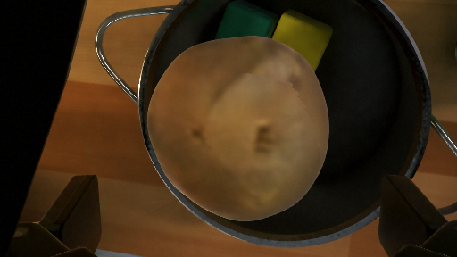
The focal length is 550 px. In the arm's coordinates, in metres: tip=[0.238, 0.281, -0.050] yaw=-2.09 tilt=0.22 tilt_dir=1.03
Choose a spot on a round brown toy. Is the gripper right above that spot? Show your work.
Round brown toy: pixel (249, 102)
Spot straight below the gripper: (260, 144)
Error right in the image ≈ -0.004 m
Error up in the image ≈ 0.017 m
Image right, in the arm's axes = (cos(yaw), sin(yaw)) = (cos(-2.09), sin(-2.09)) = (-0.496, -0.868)
Image up, in the arm's axes = (-sin(yaw), cos(yaw)) = (0.868, -0.496)
Move = error right · image right + error up · image up = -0.004 · (-0.496, -0.868) + 0.017 · (0.868, -0.496) = (0.017, -0.005) m
Target = tip + move = (0.238, 0.281) + (0.017, -0.005) = (0.255, 0.276) m
Length of the move = √(0.017² + (-0.005)²) = 0.018 m
Lined up (within 0.02 m)? 0.018 < 0.02, so yes
